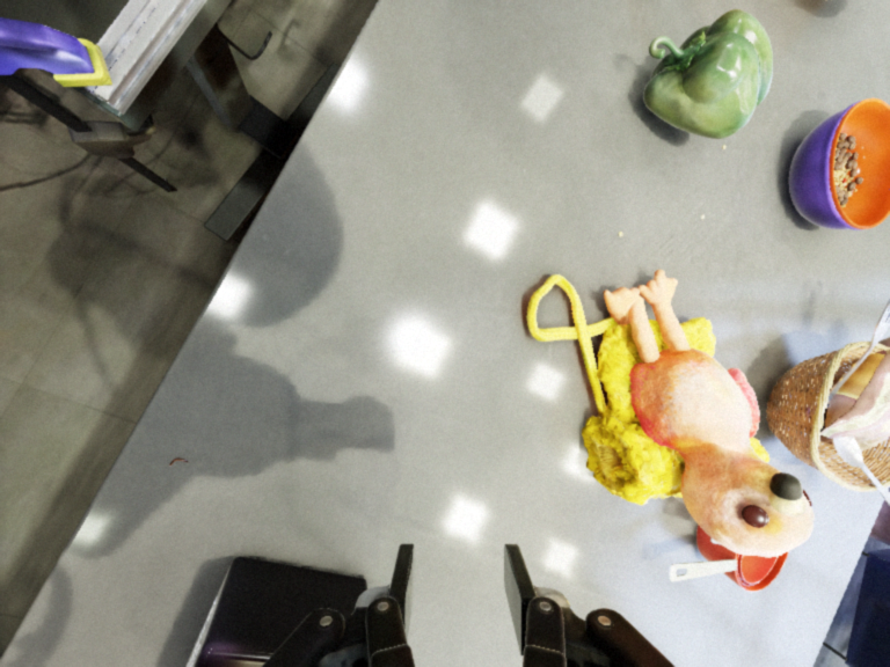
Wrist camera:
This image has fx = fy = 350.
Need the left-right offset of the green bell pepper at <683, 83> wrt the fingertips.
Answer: Looks like 194 mm to the right.
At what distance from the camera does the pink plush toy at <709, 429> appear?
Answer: The camera is 273 mm from the pink plush toy at <709, 429>.
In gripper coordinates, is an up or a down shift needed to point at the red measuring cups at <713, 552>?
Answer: To aim directly at the red measuring cups at <713, 552>, the end effector must shift, in its own frame, down.
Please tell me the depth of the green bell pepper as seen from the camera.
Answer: Approximately 292 mm.
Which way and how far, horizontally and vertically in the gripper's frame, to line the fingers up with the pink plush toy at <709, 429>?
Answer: In the gripper's frame, pointing the fingers straight at the pink plush toy at <709, 429> calls for a shift of 202 mm to the right and 37 mm up.
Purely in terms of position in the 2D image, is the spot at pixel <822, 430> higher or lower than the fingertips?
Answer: The spot at pixel <822, 430> is higher in the 2D image.
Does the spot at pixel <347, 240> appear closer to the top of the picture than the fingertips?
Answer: Yes.
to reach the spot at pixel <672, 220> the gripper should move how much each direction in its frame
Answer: 232 mm to the right, 234 mm up and 189 mm forward, gripper frame.
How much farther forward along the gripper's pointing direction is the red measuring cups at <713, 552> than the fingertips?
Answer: Estimated 234 mm.
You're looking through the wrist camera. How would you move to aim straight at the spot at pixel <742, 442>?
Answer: It needs 231 mm to the right and 26 mm up.
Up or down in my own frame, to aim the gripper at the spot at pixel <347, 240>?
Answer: For pointing at the spot at pixel <347, 240>, the required vertical shift in the tool frame is up.
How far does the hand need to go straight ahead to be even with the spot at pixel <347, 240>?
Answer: Estimated 92 mm.
